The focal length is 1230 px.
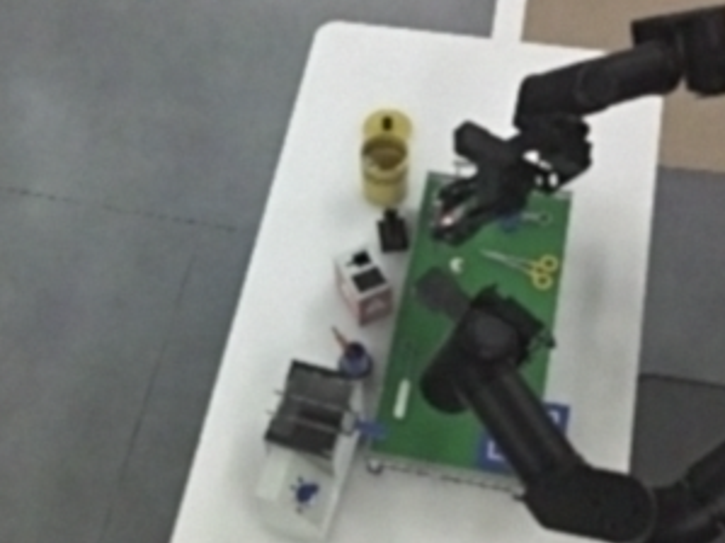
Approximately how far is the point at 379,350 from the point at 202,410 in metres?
0.94

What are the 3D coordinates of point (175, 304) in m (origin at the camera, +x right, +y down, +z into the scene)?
(-0.451, 0.079, 2.959)

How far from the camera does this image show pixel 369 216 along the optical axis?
2111 millimetres

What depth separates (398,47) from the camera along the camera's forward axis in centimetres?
231.0

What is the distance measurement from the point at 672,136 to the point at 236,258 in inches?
44.63

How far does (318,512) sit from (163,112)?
1765 mm

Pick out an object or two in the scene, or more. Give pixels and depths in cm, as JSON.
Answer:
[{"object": "tub", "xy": [377, 185], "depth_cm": 206.7}]

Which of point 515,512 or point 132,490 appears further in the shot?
point 132,490

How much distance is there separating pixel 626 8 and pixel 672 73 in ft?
5.42

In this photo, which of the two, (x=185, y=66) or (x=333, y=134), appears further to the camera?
(x=185, y=66)

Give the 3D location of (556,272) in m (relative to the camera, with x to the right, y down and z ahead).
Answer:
(0.303, 0.002, 1.960)

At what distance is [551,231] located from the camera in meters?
2.00

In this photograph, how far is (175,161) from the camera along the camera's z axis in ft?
10.45

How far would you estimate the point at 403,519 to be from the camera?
71.92 inches

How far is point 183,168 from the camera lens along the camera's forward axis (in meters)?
3.17

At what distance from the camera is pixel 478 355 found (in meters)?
1.45

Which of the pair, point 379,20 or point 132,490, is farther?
point 379,20

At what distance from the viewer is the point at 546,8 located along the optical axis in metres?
3.40
